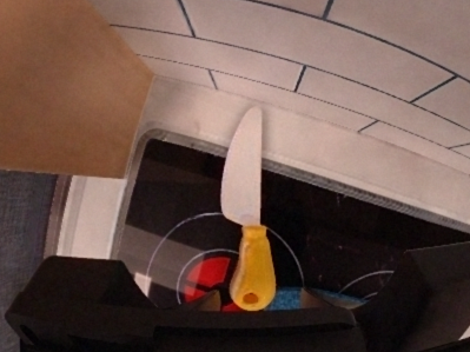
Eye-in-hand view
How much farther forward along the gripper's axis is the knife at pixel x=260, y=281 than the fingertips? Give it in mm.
12 mm
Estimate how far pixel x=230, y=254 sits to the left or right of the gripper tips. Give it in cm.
2 cm to the left
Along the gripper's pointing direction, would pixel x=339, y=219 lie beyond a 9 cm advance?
no
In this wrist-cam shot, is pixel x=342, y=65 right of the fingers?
yes
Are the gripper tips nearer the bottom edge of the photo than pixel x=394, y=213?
yes
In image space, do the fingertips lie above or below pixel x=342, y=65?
below
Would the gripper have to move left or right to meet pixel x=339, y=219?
right
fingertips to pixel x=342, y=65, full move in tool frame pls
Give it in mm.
31 mm to the right, then 117 mm up, then 11 mm forward
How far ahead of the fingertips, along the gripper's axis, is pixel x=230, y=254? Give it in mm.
35 mm
